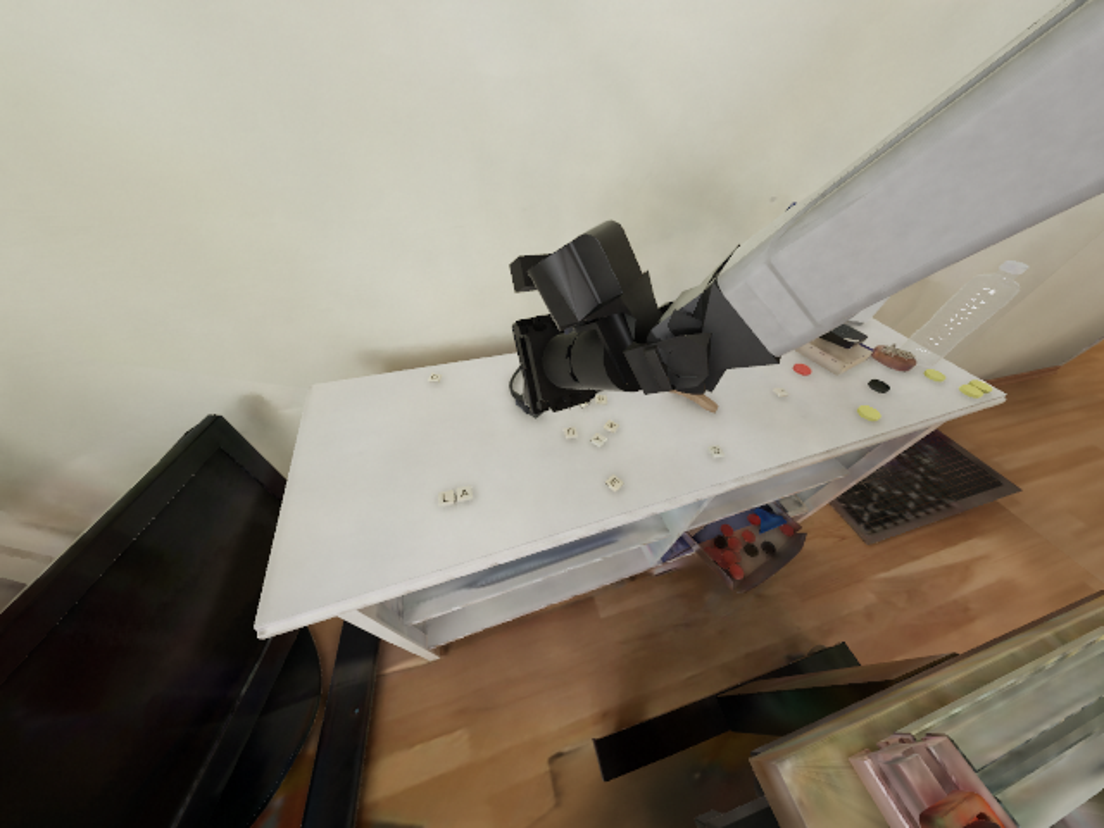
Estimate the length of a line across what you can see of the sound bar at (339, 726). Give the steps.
Real span: about 9.7 cm
Edges: (322, 723), (367, 732)
Span in the image = sqrt((367 - 322)^2 + (732 - 723)^2) = 46 px
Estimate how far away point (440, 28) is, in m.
0.37
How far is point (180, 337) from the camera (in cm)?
52.4
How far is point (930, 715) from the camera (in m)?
0.21
